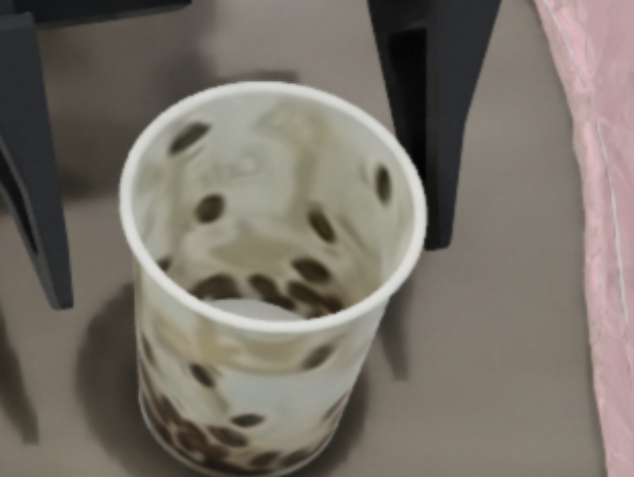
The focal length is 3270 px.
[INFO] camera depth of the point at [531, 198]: 0.954 m
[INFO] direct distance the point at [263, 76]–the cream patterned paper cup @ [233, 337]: 0.168 m
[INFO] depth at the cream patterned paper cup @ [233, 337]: 0.818 m
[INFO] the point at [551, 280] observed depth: 0.938 m
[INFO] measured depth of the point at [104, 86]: 0.960 m
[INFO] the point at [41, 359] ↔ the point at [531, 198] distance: 0.154 m
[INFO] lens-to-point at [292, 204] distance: 0.883 m
